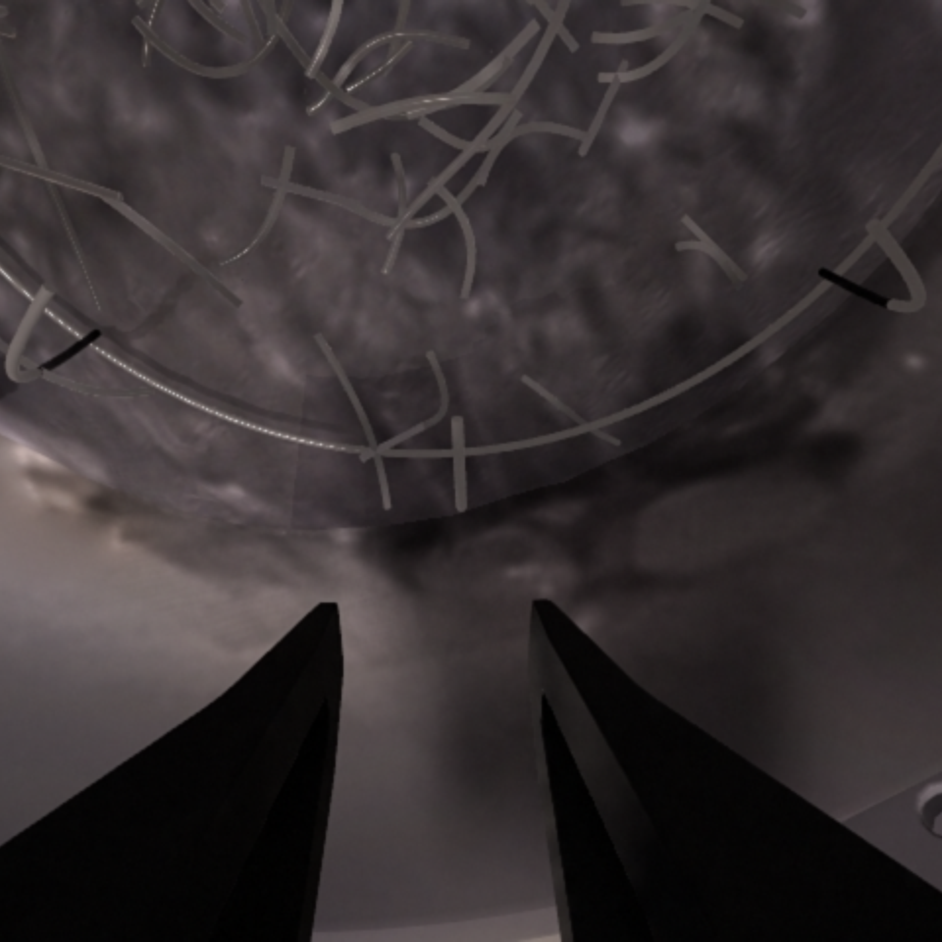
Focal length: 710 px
[request] How far to the side of the end effector does the thin curved wire at 913,279 lie (cm)? A rough figure will do. Digits only. Use signs: + is right.
[reply] 8
[request] Which of the spot at pixel 585,413 and the spot at pixel 742,140 sits nearer to my fingertips?
[reply] spot at pixel 585,413
[request] Please say distance from gripper finger tip until the spot at pixel 197,53. Give it in cm. A rough figure will do. Digits only.
[reply] 13
[request] After a 1 centimeter push forward along its pointing axis, is the end effector still shy of the thin curved wire at 913,279? Yes or no?
[reply] yes
